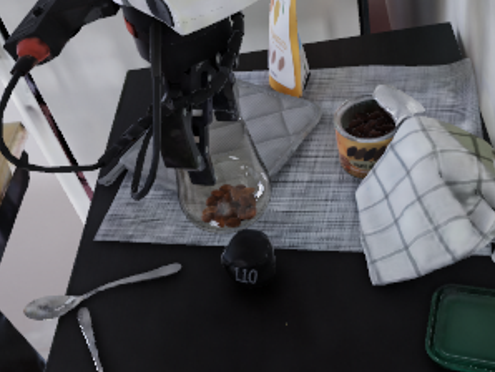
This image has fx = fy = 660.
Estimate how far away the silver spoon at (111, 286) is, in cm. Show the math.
Real size ≈ 17.3 cm
Opposite edges: (25, 315), (179, 264)
Apparent size = √((179 - 25)² + (315 - 264)²) = 162 px
Distance = focal length × real size / apparent size = 660 × 17.3 / 162 = 70.5 cm
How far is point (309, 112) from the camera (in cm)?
86.8
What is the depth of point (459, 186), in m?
0.68
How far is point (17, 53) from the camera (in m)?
0.45
